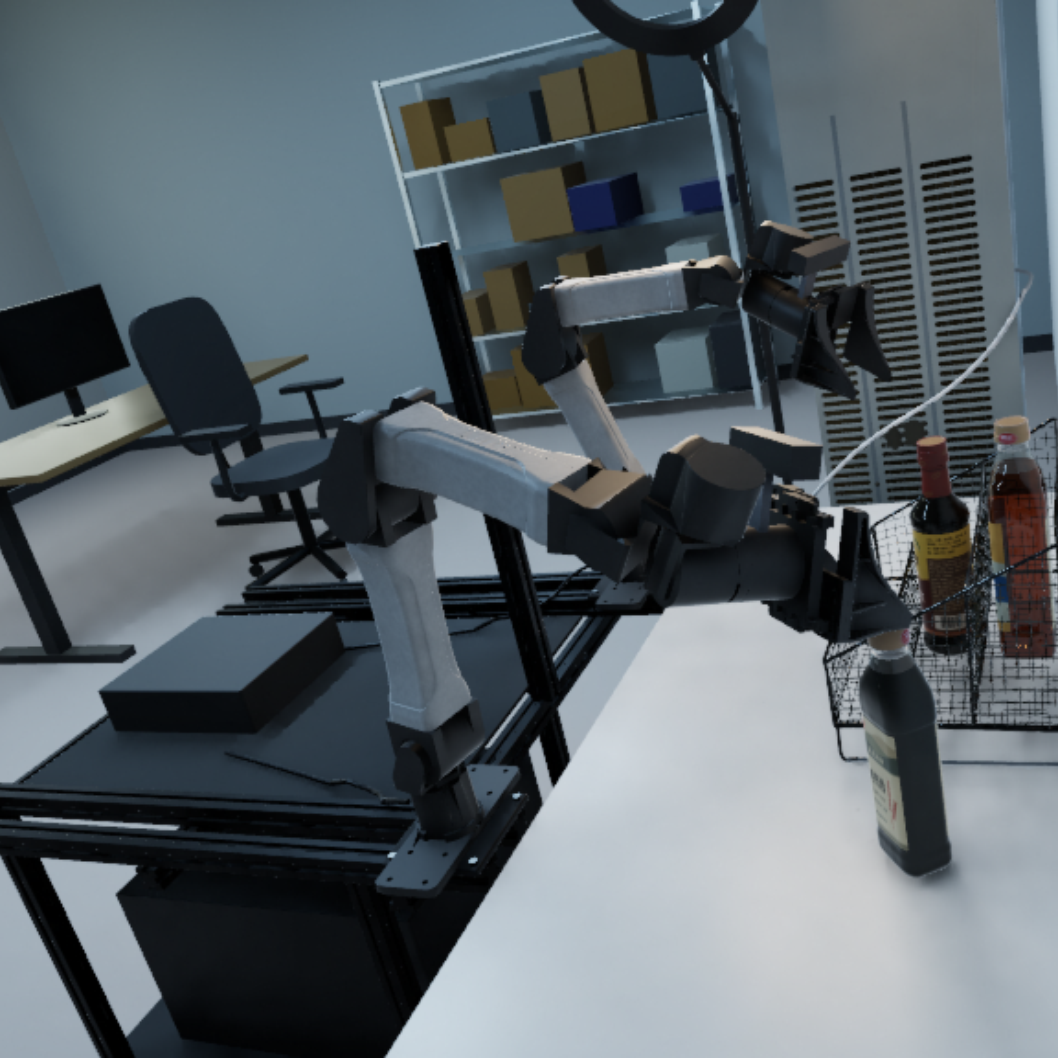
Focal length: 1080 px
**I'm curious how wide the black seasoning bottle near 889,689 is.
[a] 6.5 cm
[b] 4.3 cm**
[a]

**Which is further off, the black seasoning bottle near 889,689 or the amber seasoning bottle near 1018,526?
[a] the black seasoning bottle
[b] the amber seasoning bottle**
[b]

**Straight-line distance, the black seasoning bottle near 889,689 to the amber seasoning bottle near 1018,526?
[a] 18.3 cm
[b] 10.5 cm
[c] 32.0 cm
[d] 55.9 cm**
[c]

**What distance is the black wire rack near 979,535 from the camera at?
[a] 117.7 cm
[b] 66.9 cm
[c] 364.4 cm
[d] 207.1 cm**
[a]

